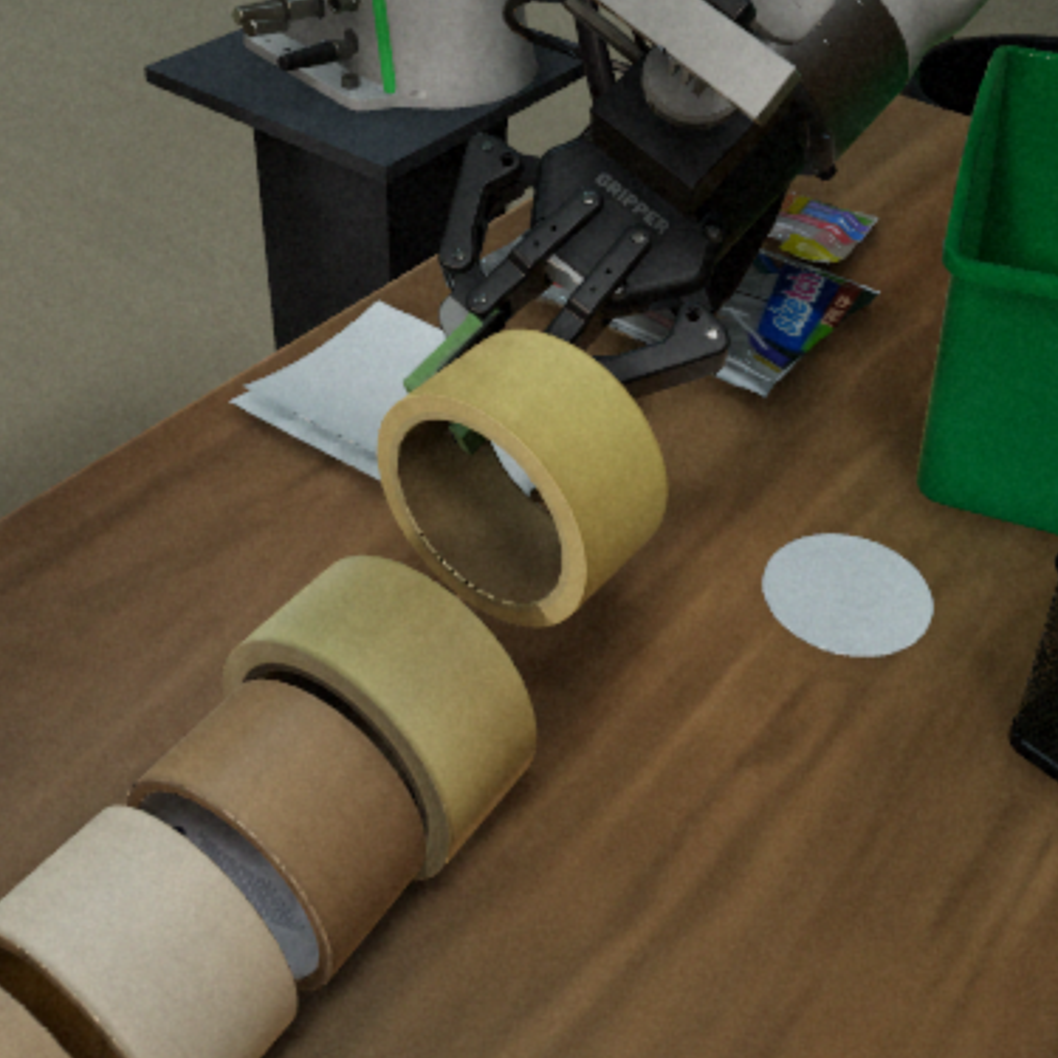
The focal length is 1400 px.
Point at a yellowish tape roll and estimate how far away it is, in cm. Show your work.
Pixel: (540, 376)
Endpoints: (431, 376), (616, 572)
Apparent size = sqrt((616 - 431)^2 + (572 - 376)^2) = 270 px
Real size ≈ 9.4 cm
Distance from the camera = focal length * real size / apparent size = 1400 * 9.4 / 270 = 48.7 cm
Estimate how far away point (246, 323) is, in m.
2.023
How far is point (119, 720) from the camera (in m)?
0.545
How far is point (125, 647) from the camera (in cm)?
57.6
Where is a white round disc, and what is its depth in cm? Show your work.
Pixel: (870, 591)
Endpoints: (764, 567), (930, 622)
Apparent size = sqrt((930 - 764)^2 + (622 - 567)^2) = 175 px
Real size ≈ 7.3 cm
Distance from the camera = focal length * real size / apparent size = 1400 * 7.3 / 175 = 58.4 cm
